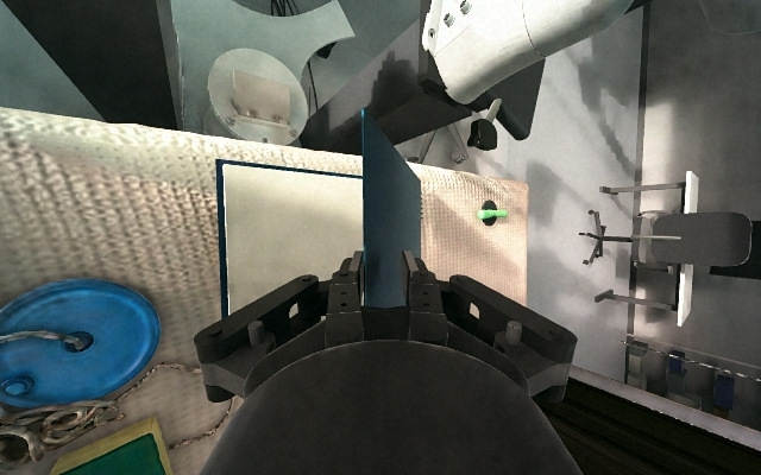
How far sideways must you move the gripper to be aligned with the beige tablecloth at pixel (94, 215) (cm)? 25.5 centimeters left or so.
I wonder which is closer to the gripper fingertips, the spot at (39, 137) or the spot at (188, 216). Nearer: the spot at (188, 216)
To reach the spot at (77, 277), how far do I go left or right, up or down, forward or back (cm)? 26.5 centimeters left, 2.7 centimeters down and 4.4 centimeters forward, gripper frame.
How deep is the beige tablecloth at pixel (94, 215) relative to the fingertips, in the gripper's pointing direction (cm)? Around 6.3 centimeters to go.
The beige tablecloth at pixel (94, 215): how far above or below the gripper axis, as the wrist camera sees it (cm)? Should be 2.3 centimeters up.
